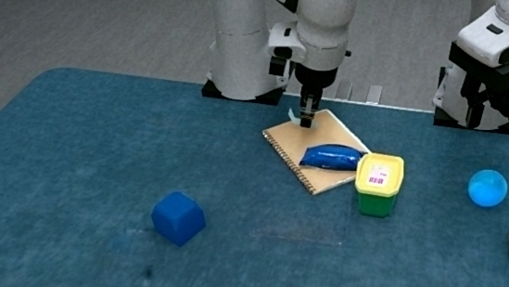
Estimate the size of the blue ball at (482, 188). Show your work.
Physical size: about 6.1 cm
Edges: (468, 188), (506, 188)
Apparent size = 506 - 468 = 38 px
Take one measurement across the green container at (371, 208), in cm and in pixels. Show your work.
Physical size: about 5.5 cm
Edges: (358, 204), (392, 206)
Apparent size = sqrt((392 - 358)^2 + (206 - 204)^2) = 34 px
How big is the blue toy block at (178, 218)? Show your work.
Physical size: about 7.9 cm
Edges: (162, 199), (192, 236)
Apparent size = sqrt((192 - 162)^2 + (236 - 199)^2) = 48 px
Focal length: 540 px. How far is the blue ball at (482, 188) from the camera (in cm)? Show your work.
Distance = focal length * physical size / apparent size = 540 * 6.1 / 38 = 86.7 cm
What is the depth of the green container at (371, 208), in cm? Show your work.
Distance = focal length * physical size / apparent size = 540 * 5.5 / 34 = 87.4 cm
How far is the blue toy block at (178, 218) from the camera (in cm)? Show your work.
Distance = focal length * physical size / apparent size = 540 * 7.9 / 48 = 88.9 cm
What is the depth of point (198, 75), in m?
2.654
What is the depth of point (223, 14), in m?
1.052
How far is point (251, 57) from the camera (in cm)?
111.4
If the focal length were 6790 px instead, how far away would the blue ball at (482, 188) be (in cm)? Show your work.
Distance = focal length * physical size / apparent size = 6790 * 6.1 / 38 = 1090.0 cm
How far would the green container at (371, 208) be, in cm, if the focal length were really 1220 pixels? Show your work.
Distance = focal length * physical size / apparent size = 1220 * 5.5 / 34 = 197.4 cm
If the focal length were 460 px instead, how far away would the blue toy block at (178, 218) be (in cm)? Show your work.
Distance = focal length * physical size / apparent size = 460 * 7.9 / 48 = 75.7 cm
